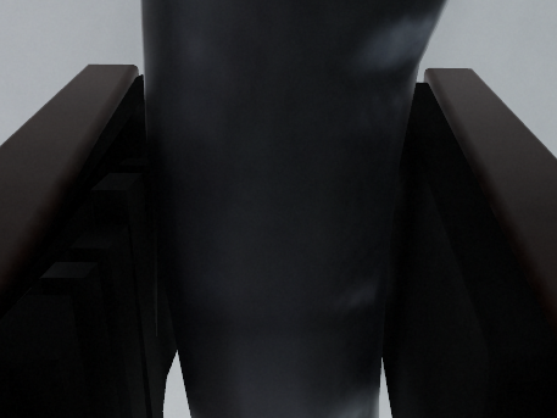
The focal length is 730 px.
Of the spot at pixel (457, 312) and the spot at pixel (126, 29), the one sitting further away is the spot at pixel (126, 29).
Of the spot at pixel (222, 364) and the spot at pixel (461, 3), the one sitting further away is the spot at pixel (461, 3).
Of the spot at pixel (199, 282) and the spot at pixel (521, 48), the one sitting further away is the spot at pixel (521, 48).
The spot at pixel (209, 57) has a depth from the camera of 0.04 meters.
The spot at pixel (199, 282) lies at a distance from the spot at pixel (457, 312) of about 0.02 meters.
